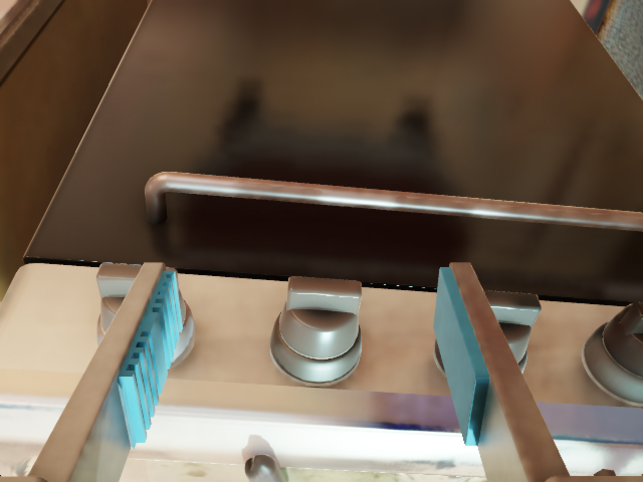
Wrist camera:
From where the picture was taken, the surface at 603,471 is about 4.0 inches away.
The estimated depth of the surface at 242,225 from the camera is 16.7 inches.
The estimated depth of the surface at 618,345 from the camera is 13.4 inches.
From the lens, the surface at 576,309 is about 15.6 inches away.
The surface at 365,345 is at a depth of 14.1 inches.
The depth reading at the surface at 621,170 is 20.7 inches.
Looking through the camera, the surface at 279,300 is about 14.8 inches away.
